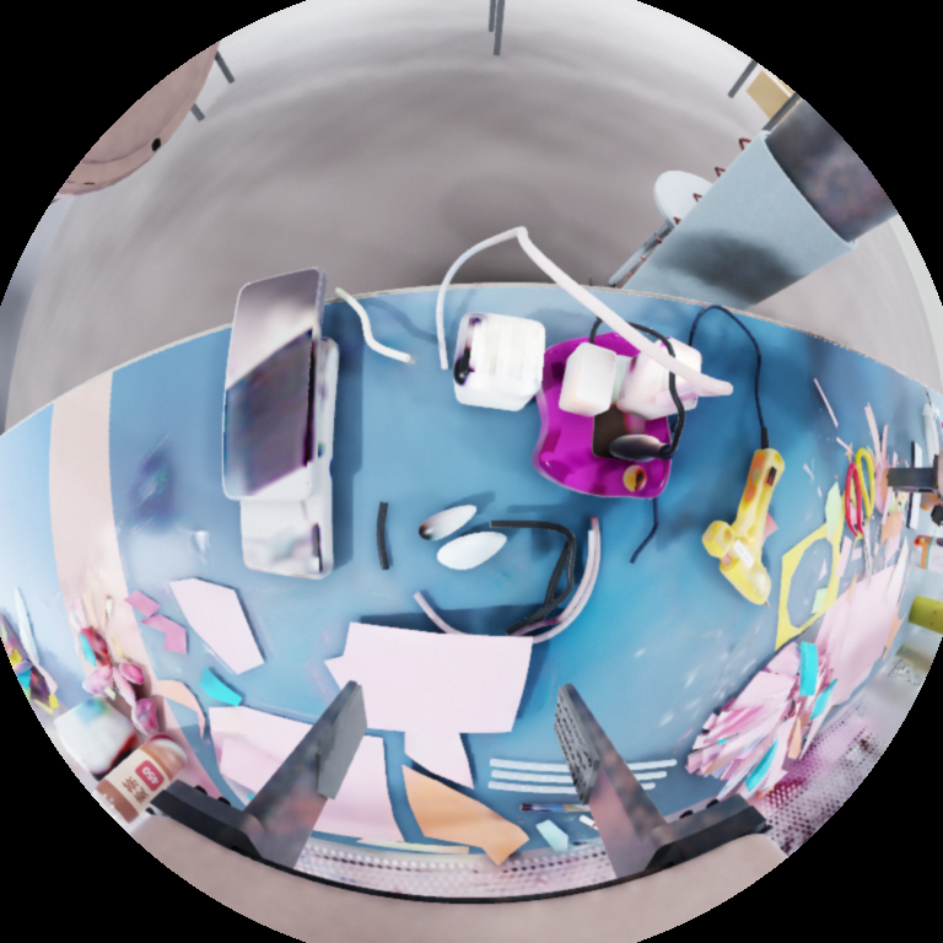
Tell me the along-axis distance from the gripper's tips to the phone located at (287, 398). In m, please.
0.061 metres
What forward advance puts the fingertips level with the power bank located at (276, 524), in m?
0.076 metres
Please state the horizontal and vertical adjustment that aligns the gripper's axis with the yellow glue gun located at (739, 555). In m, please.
right by 0.211 metres, up by 0.043 metres
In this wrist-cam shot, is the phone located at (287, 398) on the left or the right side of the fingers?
left
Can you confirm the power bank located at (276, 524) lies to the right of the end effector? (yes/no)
no
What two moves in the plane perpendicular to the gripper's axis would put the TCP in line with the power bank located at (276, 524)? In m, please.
left by 0.124 metres, up by 0.072 metres
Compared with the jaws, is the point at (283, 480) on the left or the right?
left
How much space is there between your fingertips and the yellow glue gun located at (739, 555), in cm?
22.9 centimetres
